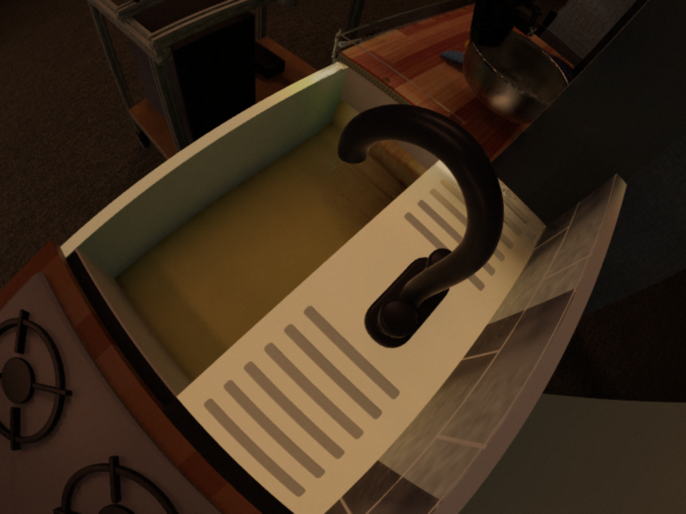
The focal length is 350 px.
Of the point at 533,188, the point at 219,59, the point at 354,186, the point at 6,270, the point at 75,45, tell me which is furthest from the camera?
the point at 75,45

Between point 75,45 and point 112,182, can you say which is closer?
point 112,182

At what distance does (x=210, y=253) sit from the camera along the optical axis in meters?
0.326

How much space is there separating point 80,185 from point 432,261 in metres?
0.970

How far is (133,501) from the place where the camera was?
6.12 inches

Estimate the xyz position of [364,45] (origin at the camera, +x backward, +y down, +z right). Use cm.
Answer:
(-34.6, -23.8, 2.5)

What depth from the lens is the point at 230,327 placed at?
0.303 m

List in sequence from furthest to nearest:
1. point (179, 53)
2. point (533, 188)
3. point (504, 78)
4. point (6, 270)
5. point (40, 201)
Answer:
1. point (40, 201)
2. point (6, 270)
3. point (179, 53)
4. point (533, 188)
5. point (504, 78)

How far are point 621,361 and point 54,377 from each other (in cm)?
132.0

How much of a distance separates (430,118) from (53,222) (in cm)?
100.2

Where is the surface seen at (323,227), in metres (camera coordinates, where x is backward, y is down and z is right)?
(-0.365, -0.030, -0.020)

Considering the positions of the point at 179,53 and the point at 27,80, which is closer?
the point at 179,53

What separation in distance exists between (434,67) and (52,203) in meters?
0.985

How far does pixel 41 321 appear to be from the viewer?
18.3cm

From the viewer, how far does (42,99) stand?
842 mm

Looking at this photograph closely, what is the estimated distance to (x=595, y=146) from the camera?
20.9 cm

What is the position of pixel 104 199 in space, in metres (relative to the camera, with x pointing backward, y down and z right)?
(-0.762, -0.151, -0.625)

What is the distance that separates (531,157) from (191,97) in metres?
0.529

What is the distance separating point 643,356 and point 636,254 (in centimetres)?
59.5

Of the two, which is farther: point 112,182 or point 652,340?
point 652,340

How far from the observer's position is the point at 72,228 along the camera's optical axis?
2.354ft

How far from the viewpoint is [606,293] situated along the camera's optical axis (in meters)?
0.721

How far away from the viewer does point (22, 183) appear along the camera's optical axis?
0.727 meters
